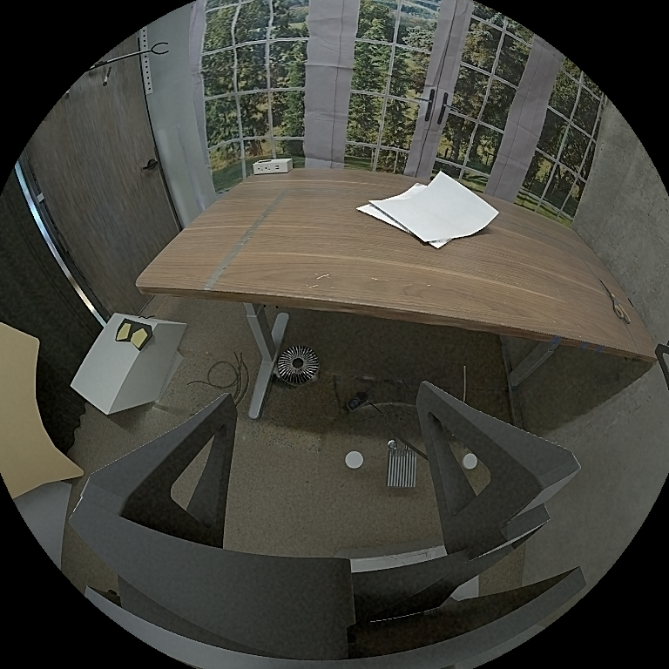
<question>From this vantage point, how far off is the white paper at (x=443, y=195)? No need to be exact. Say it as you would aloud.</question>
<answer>Fifty-seven centimetres.</answer>
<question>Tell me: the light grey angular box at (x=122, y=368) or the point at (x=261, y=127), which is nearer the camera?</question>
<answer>The point at (x=261, y=127).</answer>
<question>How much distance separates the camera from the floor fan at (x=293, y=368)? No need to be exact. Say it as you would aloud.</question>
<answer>One hundred eighteen centimetres.</answer>
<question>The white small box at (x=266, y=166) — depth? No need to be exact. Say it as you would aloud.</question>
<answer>Seventy-six centimetres.</answer>
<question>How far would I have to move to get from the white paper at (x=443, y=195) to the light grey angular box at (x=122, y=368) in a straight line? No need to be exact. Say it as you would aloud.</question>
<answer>One hundred fifty centimetres.</answer>
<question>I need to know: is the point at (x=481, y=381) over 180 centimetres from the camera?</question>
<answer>No.</answer>
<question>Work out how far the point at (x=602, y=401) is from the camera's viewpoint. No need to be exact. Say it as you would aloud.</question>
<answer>Fifty-three centimetres.</answer>
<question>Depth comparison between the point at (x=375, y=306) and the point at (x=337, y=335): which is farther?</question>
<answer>The point at (x=337, y=335).</answer>
